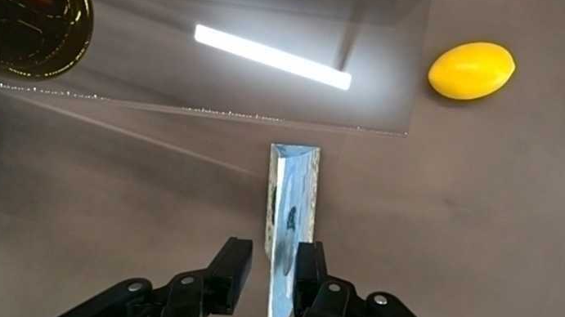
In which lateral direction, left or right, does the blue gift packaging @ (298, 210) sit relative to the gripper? right
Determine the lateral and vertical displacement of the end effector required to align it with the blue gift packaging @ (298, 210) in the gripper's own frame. 1.5 centimeters to the right; 2.2 centimeters up
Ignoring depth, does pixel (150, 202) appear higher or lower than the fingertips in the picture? higher
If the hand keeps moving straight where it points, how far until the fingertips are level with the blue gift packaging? ~2.5 centimeters
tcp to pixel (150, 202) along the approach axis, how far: ~13.6 centimeters
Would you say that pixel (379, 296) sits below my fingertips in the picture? yes
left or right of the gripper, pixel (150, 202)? left
